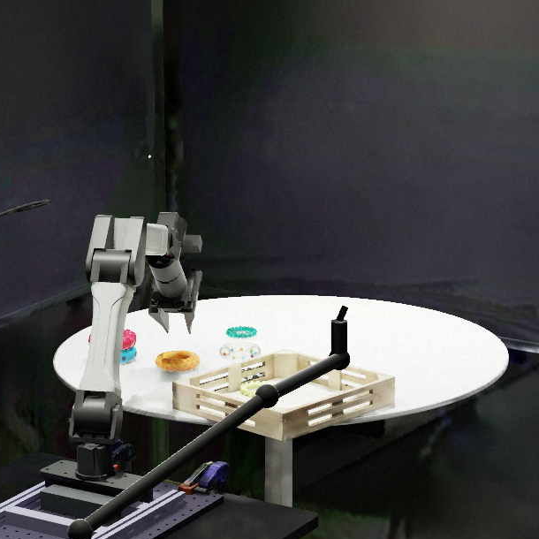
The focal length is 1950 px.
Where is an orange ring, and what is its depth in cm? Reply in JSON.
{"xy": [185, 363], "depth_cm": 381.1}
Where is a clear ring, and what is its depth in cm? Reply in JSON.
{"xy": [245, 350], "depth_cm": 387.8}
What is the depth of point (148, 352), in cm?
396.3
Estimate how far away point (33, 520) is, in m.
3.278
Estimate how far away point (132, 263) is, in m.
3.383
